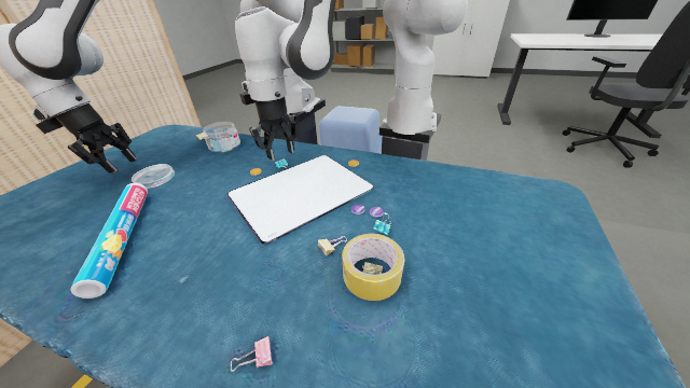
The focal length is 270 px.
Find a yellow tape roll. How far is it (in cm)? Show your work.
Position in the image: (386, 286)
Edge pixels: (373, 234), (373, 300)
Size in pixels = 300 − 234 = 66 px
Real size ≈ 10.9 cm
Depth = focal length × real size / size in pixels = 270 × 10.9 / 66 = 44.6 cm
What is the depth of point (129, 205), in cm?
59.1
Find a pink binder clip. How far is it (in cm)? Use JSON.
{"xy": [266, 360], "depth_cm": 35.1}
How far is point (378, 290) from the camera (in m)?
0.410
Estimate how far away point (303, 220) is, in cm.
58.1
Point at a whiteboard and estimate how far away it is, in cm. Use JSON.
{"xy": [263, 203], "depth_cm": 63.4}
